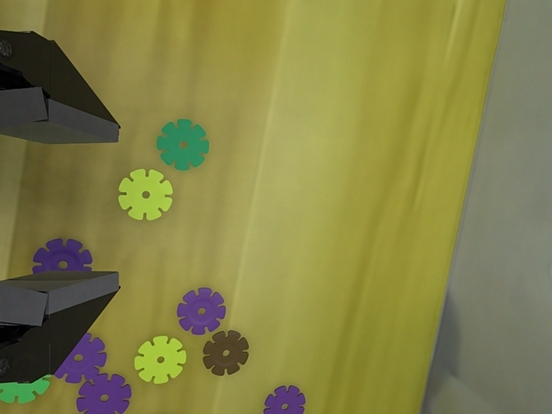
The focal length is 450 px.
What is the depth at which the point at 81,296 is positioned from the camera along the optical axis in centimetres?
13.5

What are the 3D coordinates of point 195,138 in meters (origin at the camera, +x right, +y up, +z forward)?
(-0.052, 0.044, 0.291)

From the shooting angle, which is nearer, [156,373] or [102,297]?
[102,297]

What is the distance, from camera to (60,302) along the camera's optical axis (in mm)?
125

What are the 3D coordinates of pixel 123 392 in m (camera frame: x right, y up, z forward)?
(-0.099, -0.120, 0.297)

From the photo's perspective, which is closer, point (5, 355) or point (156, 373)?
point (5, 355)

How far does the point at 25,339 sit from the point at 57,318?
12mm

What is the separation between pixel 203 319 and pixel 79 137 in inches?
7.40

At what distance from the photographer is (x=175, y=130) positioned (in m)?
0.286

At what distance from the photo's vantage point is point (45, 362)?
0.120 m

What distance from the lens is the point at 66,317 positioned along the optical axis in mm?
128

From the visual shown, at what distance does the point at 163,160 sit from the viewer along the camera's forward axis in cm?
28.7

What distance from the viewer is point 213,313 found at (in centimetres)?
30.8

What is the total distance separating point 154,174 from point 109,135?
0.452 feet

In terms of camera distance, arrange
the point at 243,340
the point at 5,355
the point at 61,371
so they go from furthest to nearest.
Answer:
the point at 243,340, the point at 61,371, the point at 5,355

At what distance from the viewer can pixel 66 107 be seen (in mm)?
128
